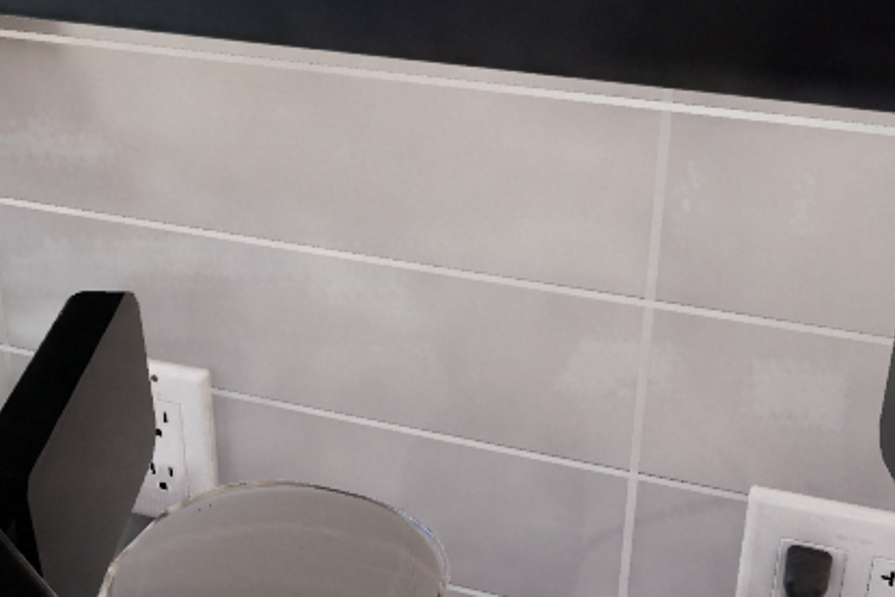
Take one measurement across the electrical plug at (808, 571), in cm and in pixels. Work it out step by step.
Real size ≈ 2.3 cm
Opposite edges: (783, 571), (830, 571)
Size in pixels = 830 - 783 = 47 px
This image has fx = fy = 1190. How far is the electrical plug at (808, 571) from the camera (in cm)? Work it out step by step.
Depth = focal length * real size / size in pixels = 1190 * 2.3 / 47 = 58.2 cm
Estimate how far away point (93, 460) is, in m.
0.117
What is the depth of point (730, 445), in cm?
61.3
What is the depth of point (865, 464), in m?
0.592
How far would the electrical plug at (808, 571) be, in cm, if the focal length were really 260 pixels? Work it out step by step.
Depth = focal length * real size / size in pixels = 260 * 2.3 / 47 = 12.7 cm
